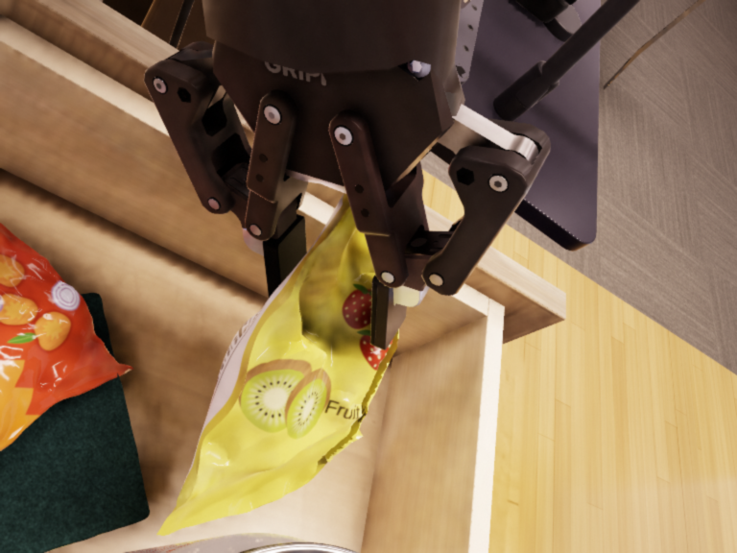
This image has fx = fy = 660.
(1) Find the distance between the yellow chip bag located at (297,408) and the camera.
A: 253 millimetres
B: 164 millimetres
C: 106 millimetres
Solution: A
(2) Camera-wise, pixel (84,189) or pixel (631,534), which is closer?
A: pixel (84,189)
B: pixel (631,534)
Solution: A
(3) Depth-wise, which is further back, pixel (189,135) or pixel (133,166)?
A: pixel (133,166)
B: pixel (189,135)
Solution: A
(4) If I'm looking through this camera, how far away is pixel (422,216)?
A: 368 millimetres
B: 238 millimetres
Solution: B
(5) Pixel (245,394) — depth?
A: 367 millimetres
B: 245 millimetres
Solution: B
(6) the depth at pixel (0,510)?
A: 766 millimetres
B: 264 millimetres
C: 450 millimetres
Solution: B
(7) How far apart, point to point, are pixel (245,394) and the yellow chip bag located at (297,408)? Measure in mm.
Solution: 21 millimetres
